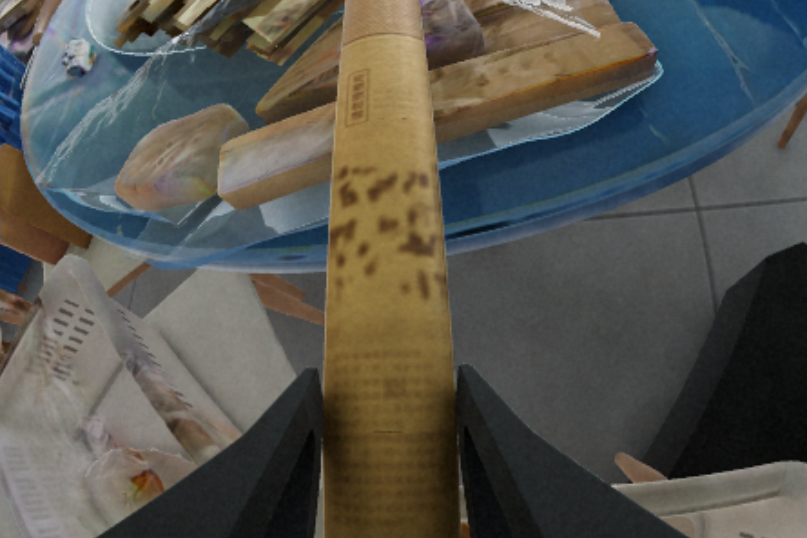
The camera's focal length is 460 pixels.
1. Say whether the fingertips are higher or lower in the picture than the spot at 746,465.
higher
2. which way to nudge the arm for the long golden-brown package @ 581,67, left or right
right
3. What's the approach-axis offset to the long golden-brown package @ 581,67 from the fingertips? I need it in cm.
15.1
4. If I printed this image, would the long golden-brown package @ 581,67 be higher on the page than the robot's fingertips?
yes
